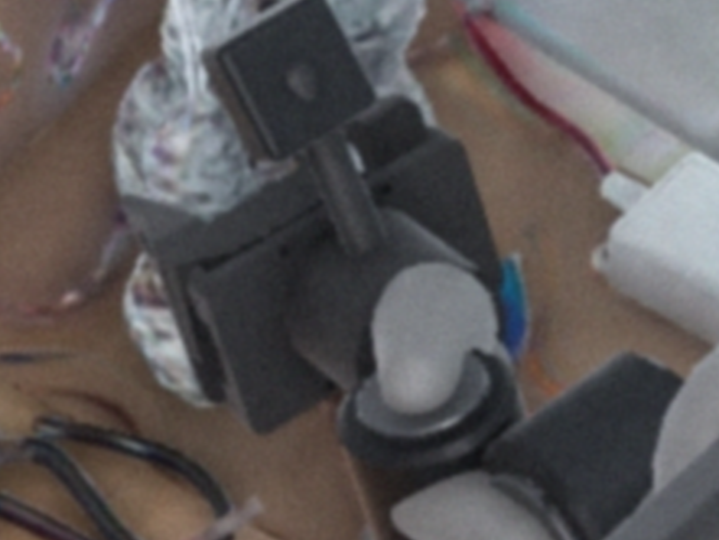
Tell me the distance from the camera to the surface at (53,24). (Unit: m) Answer: 2.05
What distance is the surface at (346,196) from the camera at? (Unit: m) Answer: 1.82
Depth reading at the surface at (388,427)? (Unit: m) Answer: 1.75
Distance, the surface at (388,427) to the surface at (684,157)? (Unit: m) Answer: 0.31
How far is the surface at (684,157) from me, looking through this camera? (Unit: m) Answer: 2.03
please estimate depth for the surface at (17,131)
(Unit: m) Answer: 2.06
Depth of the surface at (557,141) from the viewer? (Unit: m) Answer: 2.07
